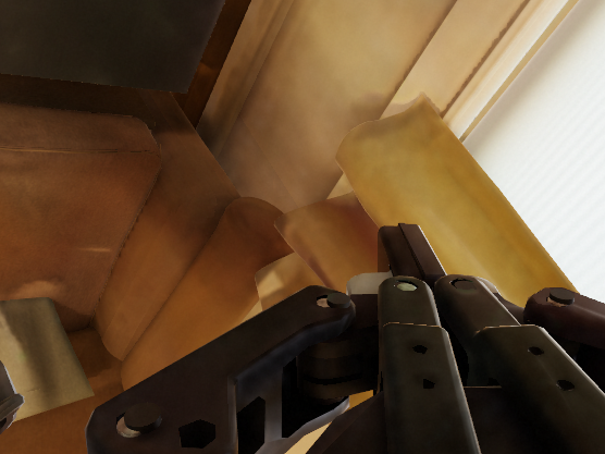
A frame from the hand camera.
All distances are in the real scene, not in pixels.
<question>How much distance lies between pixel x=257, y=199 and pixel x=105, y=250, point to point? A rough figure will do.</question>
<answer>37 cm</answer>
<question>i need the depth for pixel x=398, y=160
A rough figure will do.</question>
<answer>92 cm</answer>
<question>what's the real distance pixel x=398, y=160 to pixel x=317, y=69
A rough figure will do.</question>
<answer>52 cm</answer>
<question>how far pixel x=542, y=428 from pixel x=51, y=38
A rough figure will do.</question>
<answer>91 cm</answer>
<question>For my depth test, please say which of pixel x=51, y=38 and pixel x=317, y=69 is the farther object.</question>
<answer>pixel x=317, y=69</answer>
